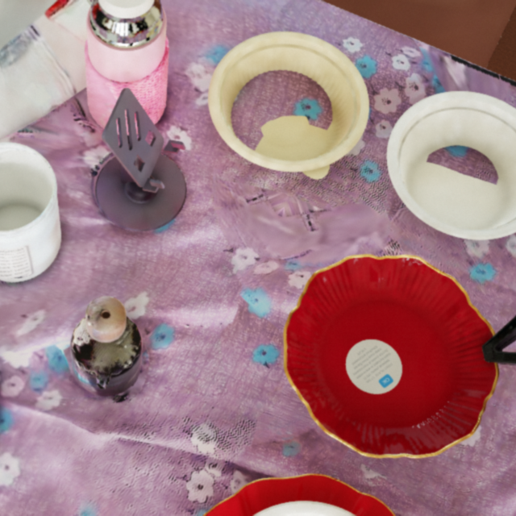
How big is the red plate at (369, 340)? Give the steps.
Physical span: about 17.2 cm
Edges: (388, 457), (392, 255)
Span in the image = sqrt((392 - 388)^2 + (457 - 255)^2) = 202 px
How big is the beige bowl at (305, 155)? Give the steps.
Physical span: about 15.2 cm
Edges: (210, 82), (367, 121)
Span in the image = sqrt((367 - 210)^2 + (121 - 82)^2) = 162 px
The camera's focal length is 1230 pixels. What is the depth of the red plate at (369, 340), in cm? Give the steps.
Depth = focal length * physical span / span in the image = 1230 * 17.2 / 202 = 104.7 cm
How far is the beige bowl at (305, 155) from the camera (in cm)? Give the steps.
Depth = focal length * physical span / span in the image = 1230 * 15.2 / 162 = 115.4 cm
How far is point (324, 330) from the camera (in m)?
1.011
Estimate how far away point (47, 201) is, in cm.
112.1
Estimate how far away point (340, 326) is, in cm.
101.4
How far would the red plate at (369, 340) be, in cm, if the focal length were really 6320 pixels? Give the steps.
Depth = focal length * physical span / span in the image = 6320 * 17.2 / 202 = 538.1 cm
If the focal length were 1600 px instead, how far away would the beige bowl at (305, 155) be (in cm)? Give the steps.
Depth = focal length * physical span / span in the image = 1600 * 15.2 / 162 = 150.1 cm
